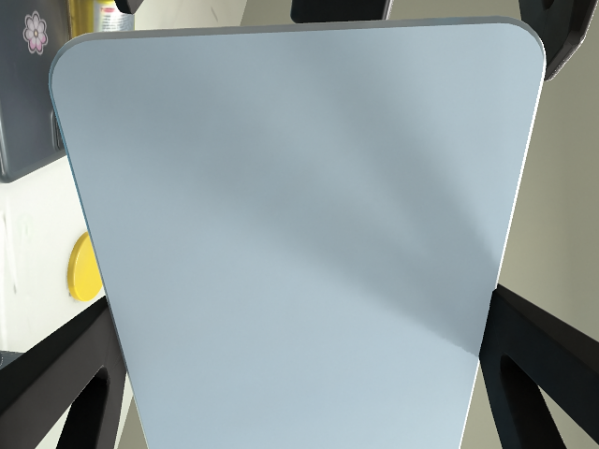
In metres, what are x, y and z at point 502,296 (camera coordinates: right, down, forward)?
(0.038, 0.014, 0.104)

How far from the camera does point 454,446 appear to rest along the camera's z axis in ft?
0.44

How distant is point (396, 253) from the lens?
0.10 metres

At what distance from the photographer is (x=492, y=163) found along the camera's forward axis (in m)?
0.09

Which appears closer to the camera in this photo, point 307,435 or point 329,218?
point 329,218

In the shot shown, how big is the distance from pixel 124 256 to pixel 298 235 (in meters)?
0.03

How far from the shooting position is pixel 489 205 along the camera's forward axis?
98 millimetres

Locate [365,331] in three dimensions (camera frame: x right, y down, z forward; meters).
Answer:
(0.013, 0.022, 0.112)

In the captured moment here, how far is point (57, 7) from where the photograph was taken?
0.975 feet

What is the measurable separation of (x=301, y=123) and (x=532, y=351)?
0.175 ft

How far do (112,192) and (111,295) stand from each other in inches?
0.89

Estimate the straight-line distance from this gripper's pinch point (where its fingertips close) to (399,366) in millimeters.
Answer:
24

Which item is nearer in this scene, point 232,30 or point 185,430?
point 232,30

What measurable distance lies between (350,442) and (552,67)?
0.310ft

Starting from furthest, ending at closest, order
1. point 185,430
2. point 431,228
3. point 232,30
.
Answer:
point 185,430, point 431,228, point 232,30

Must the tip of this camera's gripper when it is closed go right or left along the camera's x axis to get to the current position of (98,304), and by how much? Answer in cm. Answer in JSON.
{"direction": "left", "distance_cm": 3.9}

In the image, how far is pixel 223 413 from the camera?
4.86 inches

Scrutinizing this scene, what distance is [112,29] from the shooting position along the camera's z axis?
0.32m

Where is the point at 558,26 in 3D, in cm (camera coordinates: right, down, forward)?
(5.2, -4.0, 11.3)

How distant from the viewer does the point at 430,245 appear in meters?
0.10

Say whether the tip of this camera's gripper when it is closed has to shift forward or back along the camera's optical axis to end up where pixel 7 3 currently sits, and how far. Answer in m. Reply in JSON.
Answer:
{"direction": "forward", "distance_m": 0.140}

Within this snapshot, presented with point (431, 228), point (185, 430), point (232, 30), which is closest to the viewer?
point (232, 30)

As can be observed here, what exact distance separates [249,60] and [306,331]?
56 millimetres

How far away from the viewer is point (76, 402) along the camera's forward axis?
0.10 m

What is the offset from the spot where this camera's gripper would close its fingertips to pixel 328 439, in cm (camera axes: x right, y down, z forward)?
(0.7, 3.2, 1.3)

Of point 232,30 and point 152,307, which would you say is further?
point 152,307

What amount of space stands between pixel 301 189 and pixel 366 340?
0.125ft
